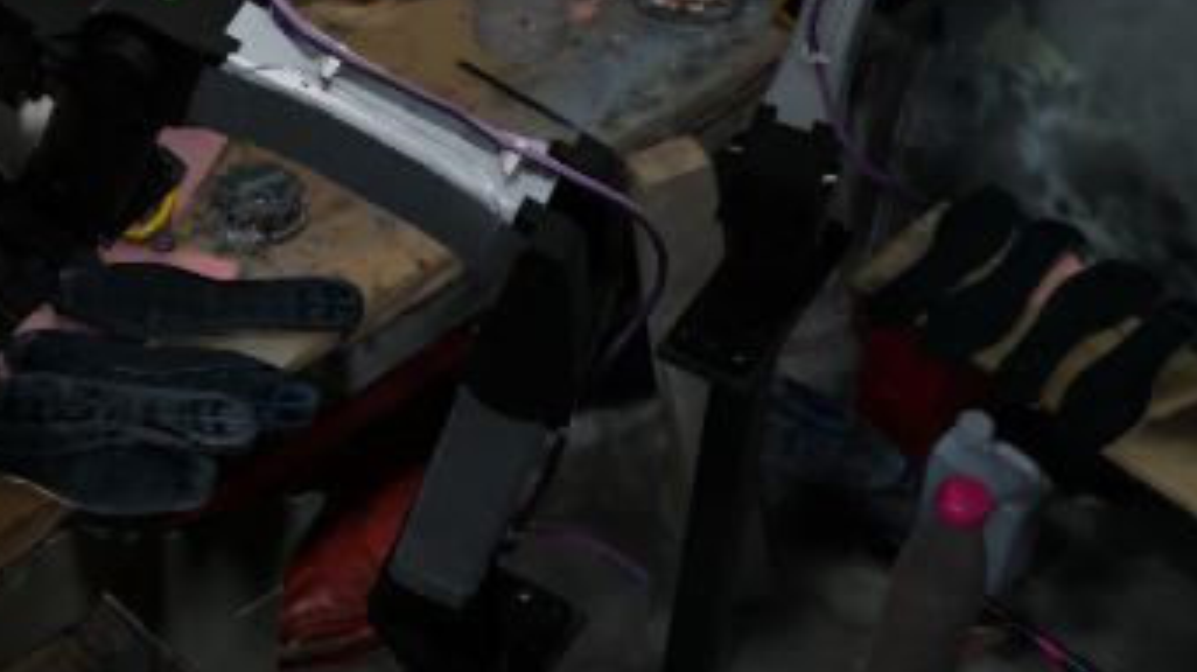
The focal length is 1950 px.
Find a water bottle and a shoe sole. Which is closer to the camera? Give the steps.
Water bottle: pixel (866, 463), depth ≈ 210.2 cm
Shoe sole: pixel (155, 295), depth ≈ 154.5 cm
Depths: 154.5 < 210.2
Answer: shoe sole
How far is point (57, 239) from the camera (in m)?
1.074
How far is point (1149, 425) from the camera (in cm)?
186.9
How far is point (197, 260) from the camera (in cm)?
158.7
